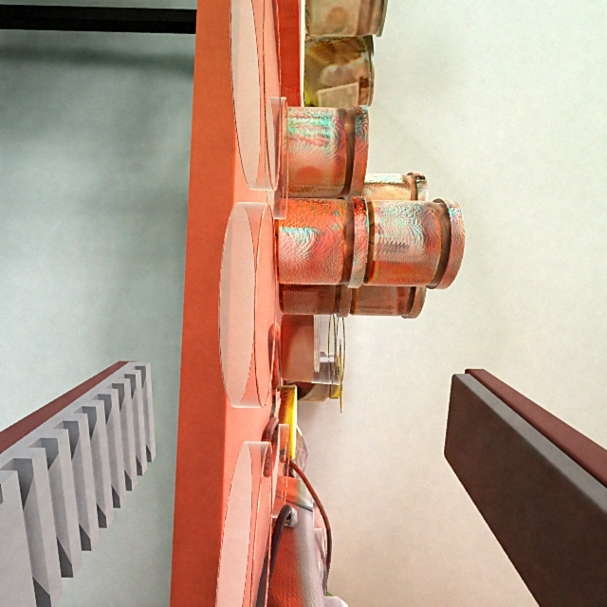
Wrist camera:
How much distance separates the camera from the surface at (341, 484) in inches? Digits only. 26.4
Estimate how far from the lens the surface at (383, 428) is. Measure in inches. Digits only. 26.8
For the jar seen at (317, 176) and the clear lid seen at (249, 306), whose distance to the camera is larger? jar
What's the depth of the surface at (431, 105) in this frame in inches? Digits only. 29.1
